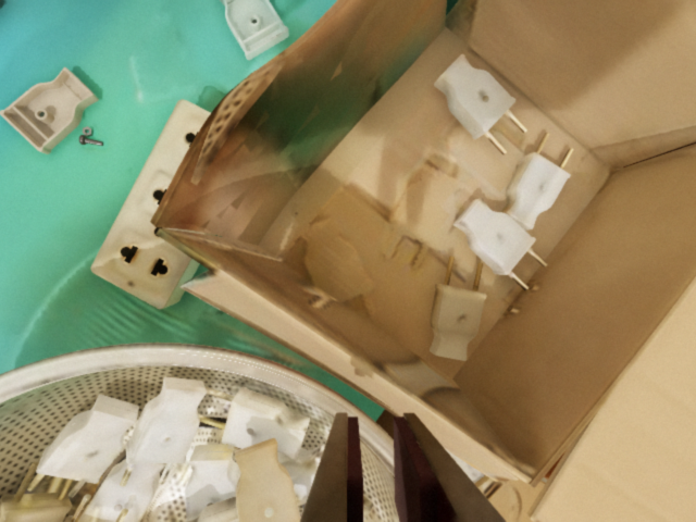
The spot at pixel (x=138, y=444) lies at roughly 18.3cm from the camera.
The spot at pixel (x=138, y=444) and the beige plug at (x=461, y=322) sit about 18.2cm from each other.
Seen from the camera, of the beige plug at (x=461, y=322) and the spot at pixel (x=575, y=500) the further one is the beige plug at (x=461, y=322).
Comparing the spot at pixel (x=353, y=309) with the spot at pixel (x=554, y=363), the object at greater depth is the spot at pixel (x=353, y=309).
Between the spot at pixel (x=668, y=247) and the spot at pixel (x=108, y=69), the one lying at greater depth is the spot at pixel (x=108, y=69).
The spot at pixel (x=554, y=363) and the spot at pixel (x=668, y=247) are 7.0cm apart.
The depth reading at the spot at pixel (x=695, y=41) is 15.5cm.
